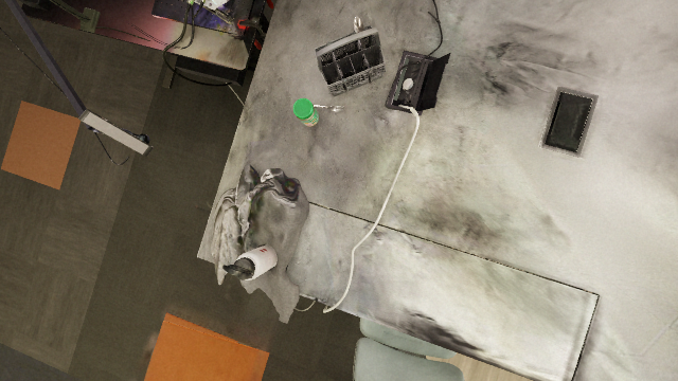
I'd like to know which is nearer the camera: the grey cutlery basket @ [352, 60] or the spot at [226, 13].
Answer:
the grey cutlery basket @ [352, 60]
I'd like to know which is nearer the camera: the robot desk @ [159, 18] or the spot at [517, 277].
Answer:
the spot at [517, 277]
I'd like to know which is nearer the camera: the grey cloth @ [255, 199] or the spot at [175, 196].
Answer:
the grey cloth @ [255, 199]
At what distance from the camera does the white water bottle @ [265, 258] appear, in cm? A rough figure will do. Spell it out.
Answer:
one hundred centimetres
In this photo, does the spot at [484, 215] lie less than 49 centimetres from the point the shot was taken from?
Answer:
nope
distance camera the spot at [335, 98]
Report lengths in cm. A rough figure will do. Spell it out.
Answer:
one hundred fourteen centimetres
